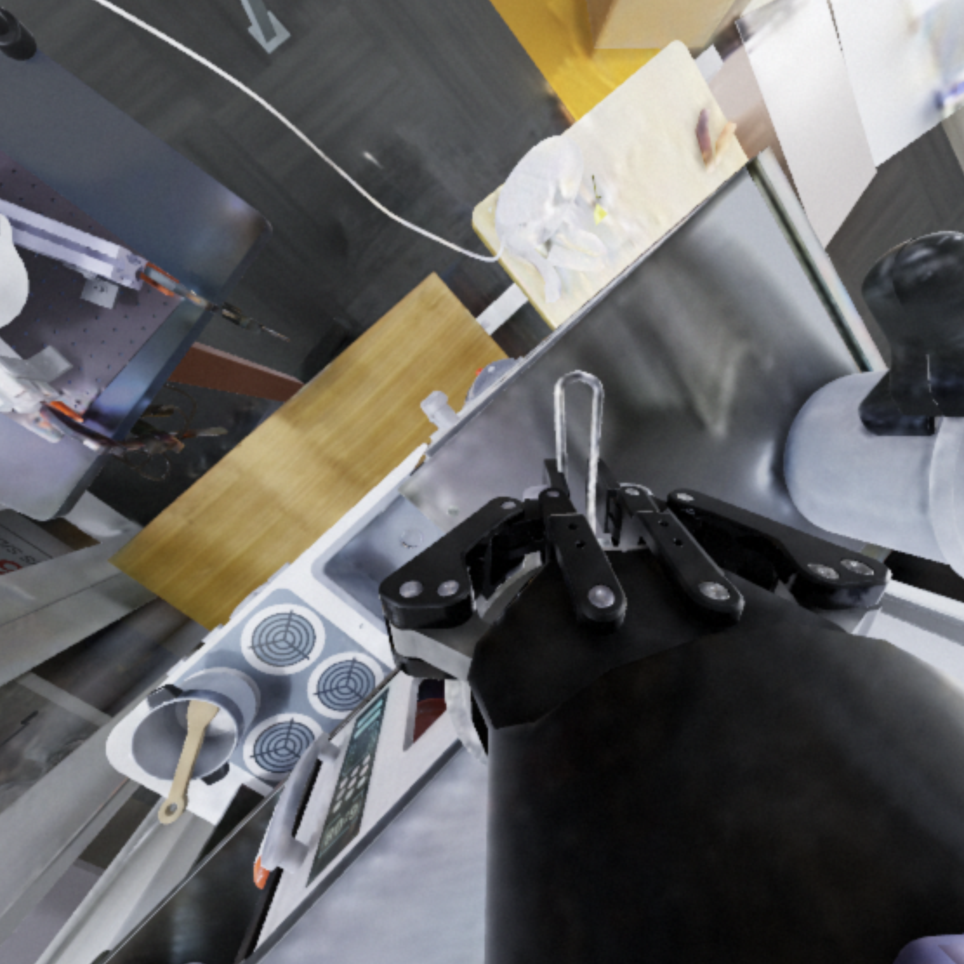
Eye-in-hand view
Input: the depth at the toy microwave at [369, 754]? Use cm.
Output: Maybe 28.3 centimetres.
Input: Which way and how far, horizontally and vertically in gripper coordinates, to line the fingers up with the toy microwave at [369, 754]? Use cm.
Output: It's 15.2 centimetres to the left and 26.3 centimetres down.
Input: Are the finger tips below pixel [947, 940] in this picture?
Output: No.
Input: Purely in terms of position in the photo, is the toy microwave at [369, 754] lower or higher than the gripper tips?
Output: In the photo, the toy microwave at [369, 754] appears lower than the gripper tips.
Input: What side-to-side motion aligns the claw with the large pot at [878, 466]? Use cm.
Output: Maybe 17.5 centimetres to the right.
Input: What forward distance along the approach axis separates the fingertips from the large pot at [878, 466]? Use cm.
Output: 0.7 centimetres in the pointing direction.
